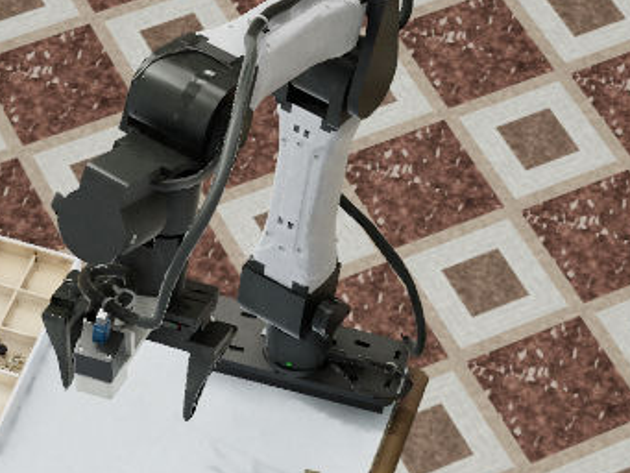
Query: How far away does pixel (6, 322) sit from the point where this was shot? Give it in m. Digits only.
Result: 2.29
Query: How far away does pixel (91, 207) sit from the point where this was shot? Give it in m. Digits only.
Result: 1.70
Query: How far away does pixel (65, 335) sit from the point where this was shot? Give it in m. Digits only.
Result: 1.83
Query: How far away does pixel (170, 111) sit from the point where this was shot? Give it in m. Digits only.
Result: 1.73
